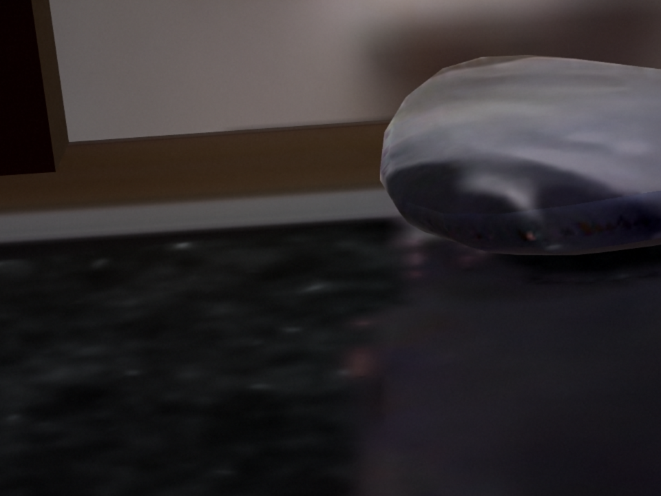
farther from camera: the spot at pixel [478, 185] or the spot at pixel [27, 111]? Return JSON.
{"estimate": "spot at pixel [27, 111]"}
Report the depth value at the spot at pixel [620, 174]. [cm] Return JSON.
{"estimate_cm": 97.0}
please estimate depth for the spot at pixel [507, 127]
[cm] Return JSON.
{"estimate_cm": 101.6}
